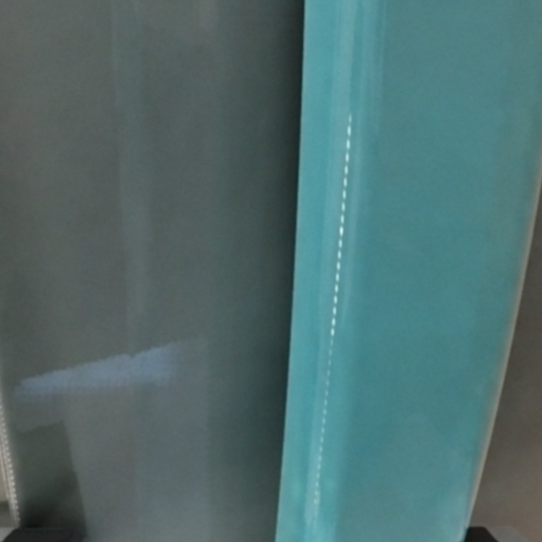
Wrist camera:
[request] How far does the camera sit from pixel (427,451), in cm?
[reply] 4.8
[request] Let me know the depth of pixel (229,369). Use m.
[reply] 0.078
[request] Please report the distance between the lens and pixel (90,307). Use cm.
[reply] 6.9
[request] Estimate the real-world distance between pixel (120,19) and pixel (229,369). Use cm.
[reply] 5.2
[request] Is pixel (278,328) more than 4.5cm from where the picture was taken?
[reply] Yep.
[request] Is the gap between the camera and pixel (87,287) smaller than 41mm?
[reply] Nope.
